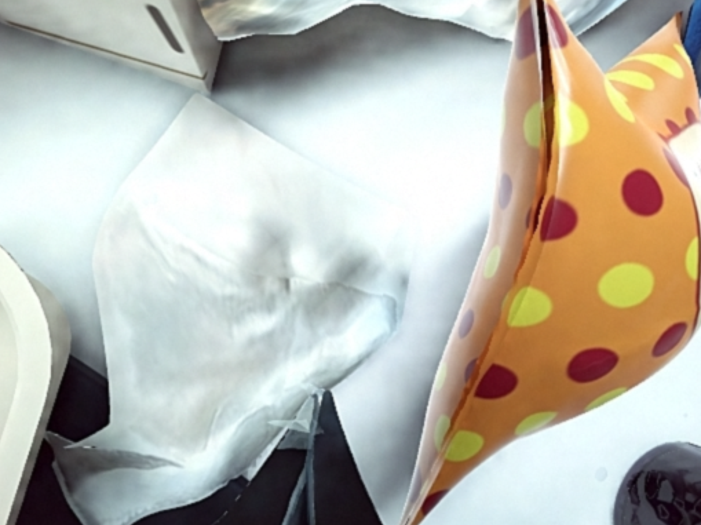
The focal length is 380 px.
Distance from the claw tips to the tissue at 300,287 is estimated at 56 millimetres.
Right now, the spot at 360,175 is 102 millimetres from the gripper tips.
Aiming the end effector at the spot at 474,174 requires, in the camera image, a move up.
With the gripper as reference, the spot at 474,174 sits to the right.
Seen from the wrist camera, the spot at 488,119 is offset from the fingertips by 71 millimetres to the right.
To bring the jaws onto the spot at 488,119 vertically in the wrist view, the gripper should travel 63 millimetres up.
